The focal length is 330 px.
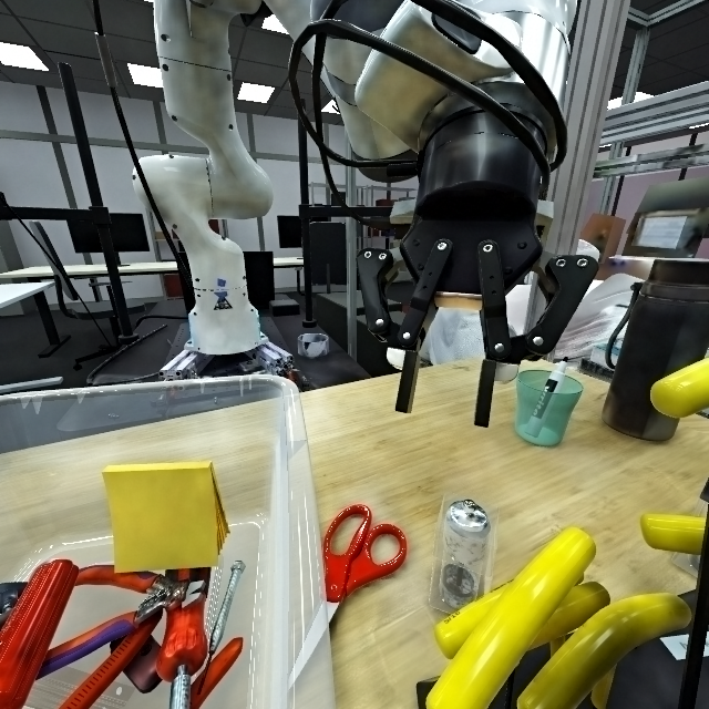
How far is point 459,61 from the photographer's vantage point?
0.562 ft

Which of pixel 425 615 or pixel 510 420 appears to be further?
pixel 510 420

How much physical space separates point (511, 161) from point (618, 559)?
0.335 meters

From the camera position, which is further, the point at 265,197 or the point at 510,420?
the point at 265,197

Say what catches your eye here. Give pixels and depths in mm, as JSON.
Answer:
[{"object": "red screwdriver", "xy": [53, 594], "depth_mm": 216}, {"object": "yellow hex key", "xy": [464, 690], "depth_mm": 88}, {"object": "yellow square block", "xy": [184, 502], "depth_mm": 243}]

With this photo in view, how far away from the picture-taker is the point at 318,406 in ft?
1.789

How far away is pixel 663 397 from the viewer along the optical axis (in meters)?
0.109

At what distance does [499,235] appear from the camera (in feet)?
0.640

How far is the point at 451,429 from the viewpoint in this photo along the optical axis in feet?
1.569

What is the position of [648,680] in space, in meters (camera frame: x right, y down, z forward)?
(0.163, 0.180, 0.183)

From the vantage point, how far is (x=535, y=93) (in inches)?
5.74

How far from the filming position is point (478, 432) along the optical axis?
470mm

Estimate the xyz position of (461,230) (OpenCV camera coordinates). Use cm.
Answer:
(6.6, -7.6, 20.3)

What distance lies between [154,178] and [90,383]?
44.3 centimetres

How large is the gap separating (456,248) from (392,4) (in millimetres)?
157

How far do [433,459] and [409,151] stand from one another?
0.342m

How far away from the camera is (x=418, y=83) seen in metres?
0.187

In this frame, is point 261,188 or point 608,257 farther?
point 608,257
